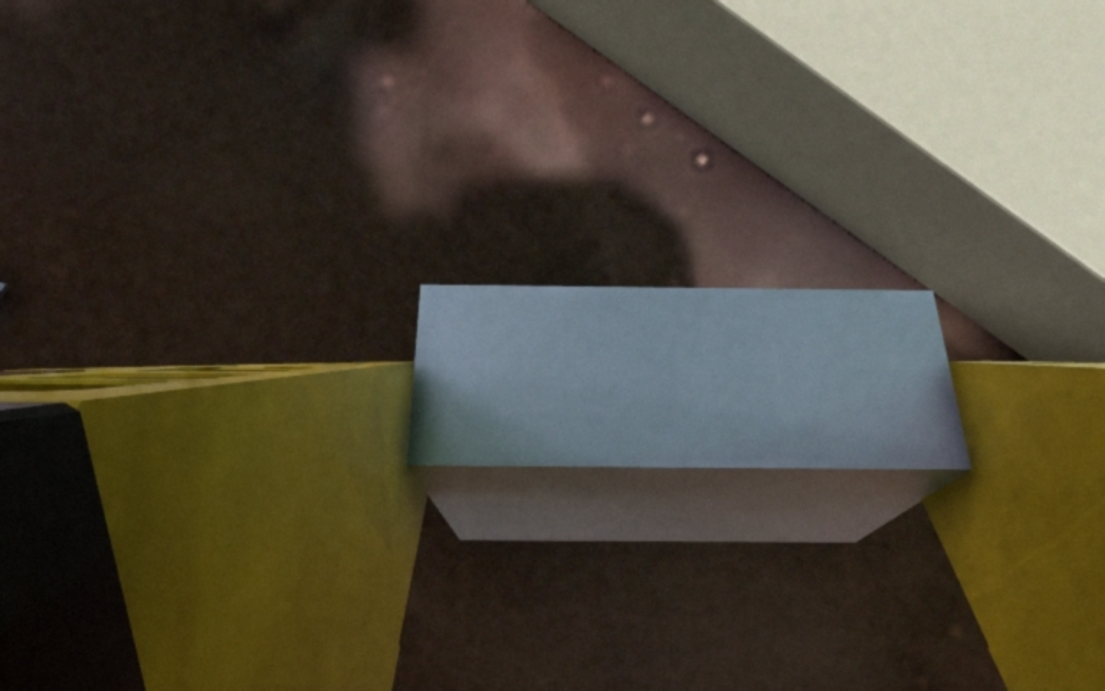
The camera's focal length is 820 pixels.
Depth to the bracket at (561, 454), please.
8.0 cm from the camera.
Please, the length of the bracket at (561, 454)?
It's about 5.5 cm long.
